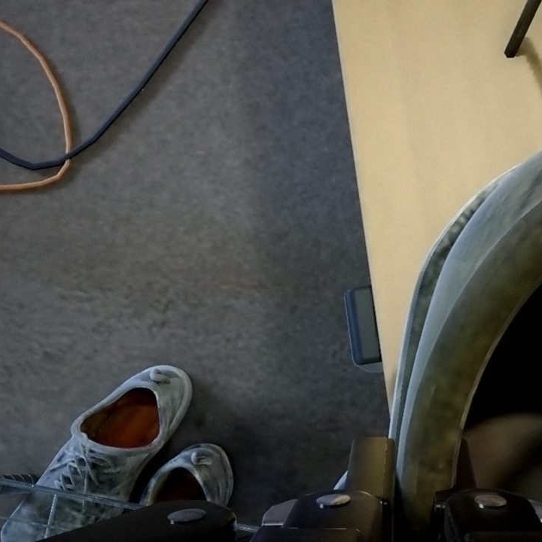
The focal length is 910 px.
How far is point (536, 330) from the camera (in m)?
0.18
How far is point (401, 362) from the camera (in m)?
0.18
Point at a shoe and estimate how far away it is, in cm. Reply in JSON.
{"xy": [138, 409], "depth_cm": 109.1}
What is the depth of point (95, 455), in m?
1.01
